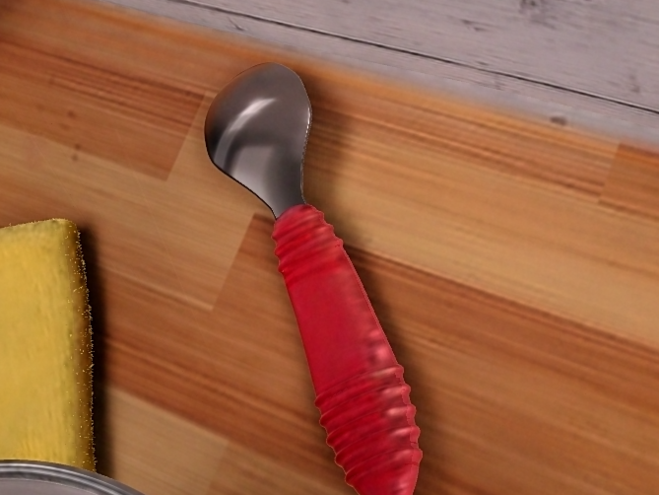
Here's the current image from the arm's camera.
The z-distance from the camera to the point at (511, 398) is 21.9 centimeters.
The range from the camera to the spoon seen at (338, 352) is 22.5 centimeters.
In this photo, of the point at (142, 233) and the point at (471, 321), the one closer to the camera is the point at (471, 321).
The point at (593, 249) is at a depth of 22.5 centimeters.
